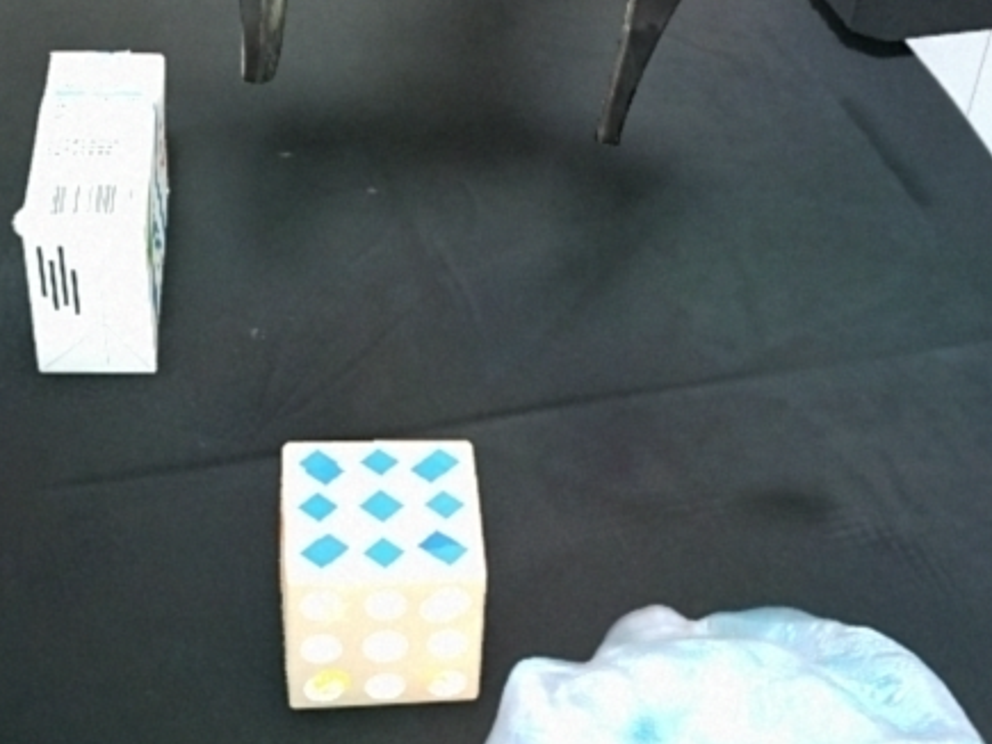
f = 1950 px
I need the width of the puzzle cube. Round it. 6 centimetres.
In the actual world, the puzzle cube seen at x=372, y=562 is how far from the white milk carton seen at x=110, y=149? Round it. 20 centimetres.
